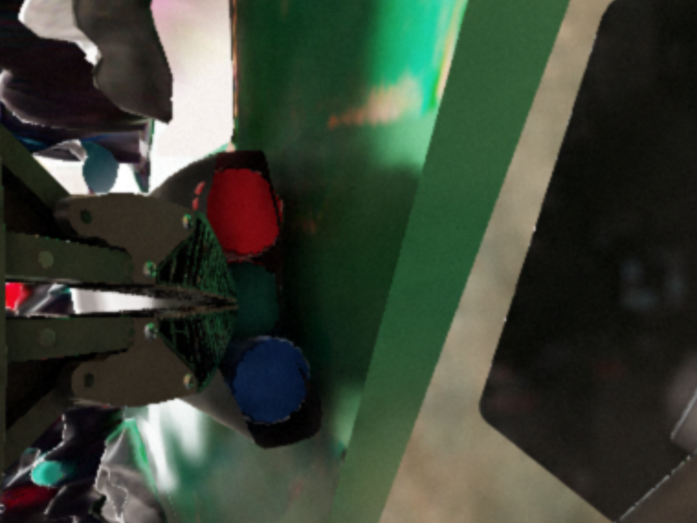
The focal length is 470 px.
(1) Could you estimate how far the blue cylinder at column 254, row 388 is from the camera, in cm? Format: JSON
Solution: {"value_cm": 19.3}
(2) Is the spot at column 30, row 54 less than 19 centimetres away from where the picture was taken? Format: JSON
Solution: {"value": false}
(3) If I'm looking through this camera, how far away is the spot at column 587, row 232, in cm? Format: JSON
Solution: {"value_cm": 55.9}
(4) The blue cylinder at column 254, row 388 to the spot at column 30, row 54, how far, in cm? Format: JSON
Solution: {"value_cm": 23.5}
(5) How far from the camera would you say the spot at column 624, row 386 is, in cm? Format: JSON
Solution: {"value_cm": 53.0}
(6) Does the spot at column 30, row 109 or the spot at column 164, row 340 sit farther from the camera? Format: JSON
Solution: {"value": "spot at column 30, row 109"}
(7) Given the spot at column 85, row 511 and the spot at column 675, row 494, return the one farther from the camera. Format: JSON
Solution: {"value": "spot at column 85, row 511"}
